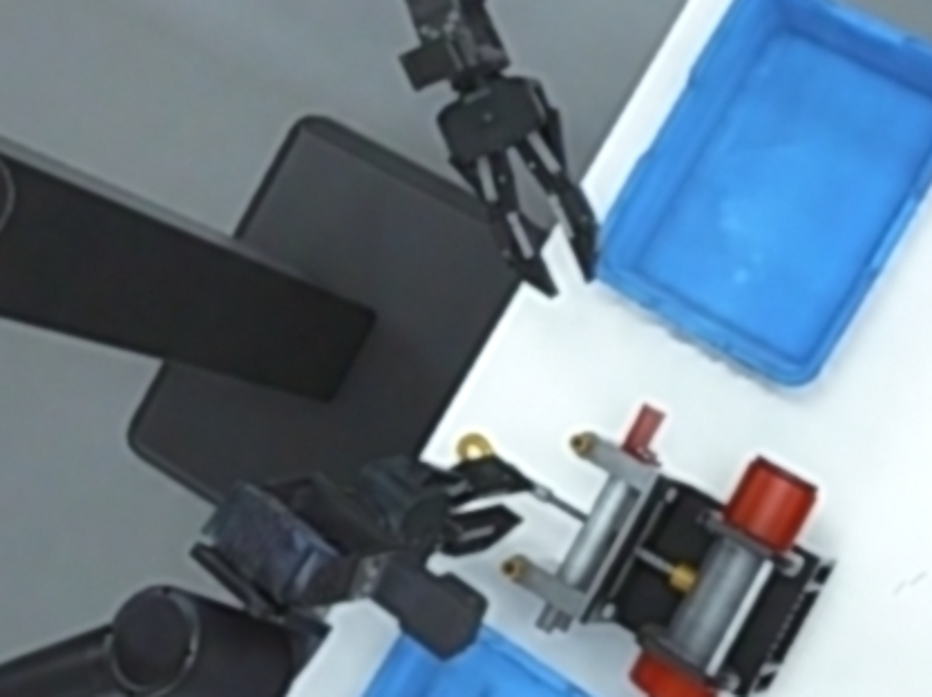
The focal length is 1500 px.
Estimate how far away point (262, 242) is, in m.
2.159
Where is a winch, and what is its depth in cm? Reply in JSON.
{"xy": [731, 624], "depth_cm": 113.6}
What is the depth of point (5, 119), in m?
2.583
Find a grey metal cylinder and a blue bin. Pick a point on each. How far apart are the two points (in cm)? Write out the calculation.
Grey metal cylinder: at (593, 532), depth ≈ 119.1 cm
Blue bin: at (776, 280), depth ≈ 136.9 cm
Gap in the image plane ≈ 26.5 cm
Depth gap = 136.9 − 119.1 = 17.8 cm
Straight-line distance = √(gap in the image plane² + depth gap²) = √(26.5² + 17.8²) = 31.9 cm
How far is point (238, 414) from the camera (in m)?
2.122
